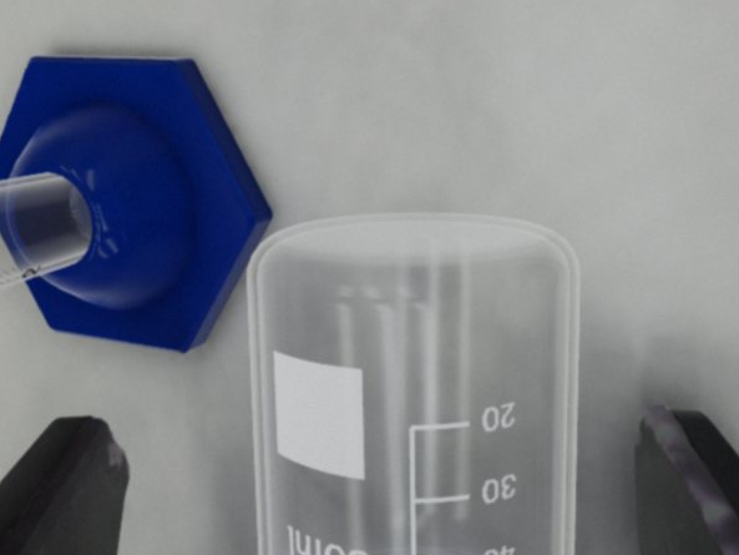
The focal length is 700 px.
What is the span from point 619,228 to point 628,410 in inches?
1.12

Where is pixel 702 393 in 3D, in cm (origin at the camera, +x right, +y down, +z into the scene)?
(4.9, 1.7, 10.4)

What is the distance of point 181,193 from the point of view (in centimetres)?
11.6

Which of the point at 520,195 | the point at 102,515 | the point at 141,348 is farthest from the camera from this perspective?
the point at 141,348

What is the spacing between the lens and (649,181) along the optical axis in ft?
0.321

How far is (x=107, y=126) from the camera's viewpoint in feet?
0.373

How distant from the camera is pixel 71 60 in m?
0.119

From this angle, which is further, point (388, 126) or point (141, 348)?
point (141, 348)

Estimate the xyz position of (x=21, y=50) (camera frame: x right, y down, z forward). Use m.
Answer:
(-0.065, -0.043, 0.130)

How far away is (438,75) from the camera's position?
0.104 m

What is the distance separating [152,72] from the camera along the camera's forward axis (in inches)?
4.47

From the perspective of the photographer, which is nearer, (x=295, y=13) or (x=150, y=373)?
(x=295, y=13)

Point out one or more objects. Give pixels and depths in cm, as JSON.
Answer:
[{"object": "clear beaker", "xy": [369, 424], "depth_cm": 7.4}, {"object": "clear graduated cylinder", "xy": [119, 262], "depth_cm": 11.4}]

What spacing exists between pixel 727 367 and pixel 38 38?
0.424 ft

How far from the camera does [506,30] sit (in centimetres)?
9.9

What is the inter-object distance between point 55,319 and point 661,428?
0.107 metres

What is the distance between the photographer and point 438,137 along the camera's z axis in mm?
107
